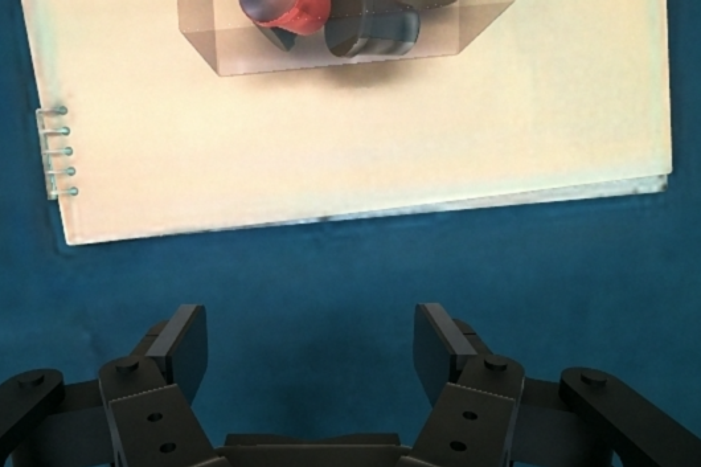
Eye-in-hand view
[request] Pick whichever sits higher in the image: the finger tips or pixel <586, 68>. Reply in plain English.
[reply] Pixel <586, 68> is higher in the image.
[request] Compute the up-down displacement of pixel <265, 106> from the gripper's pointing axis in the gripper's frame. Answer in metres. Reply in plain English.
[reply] It's 0.072 m up.
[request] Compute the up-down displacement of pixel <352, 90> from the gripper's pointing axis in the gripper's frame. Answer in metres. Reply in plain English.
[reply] It's 0.080 m up.
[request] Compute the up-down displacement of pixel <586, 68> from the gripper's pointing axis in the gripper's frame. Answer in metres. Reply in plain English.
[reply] It's 0.090 m up.
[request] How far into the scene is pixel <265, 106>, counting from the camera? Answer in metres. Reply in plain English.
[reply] Pixel <265, 106> sits about 0.228 m away.
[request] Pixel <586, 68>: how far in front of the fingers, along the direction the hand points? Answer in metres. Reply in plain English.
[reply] 0.094 m in the pointing direction.
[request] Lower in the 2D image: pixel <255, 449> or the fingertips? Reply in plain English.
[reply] In the 2D image, pixel <255, 449> appears lower than the fingertips.
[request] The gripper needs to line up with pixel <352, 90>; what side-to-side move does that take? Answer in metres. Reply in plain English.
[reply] My estimate is 0.020 m right.
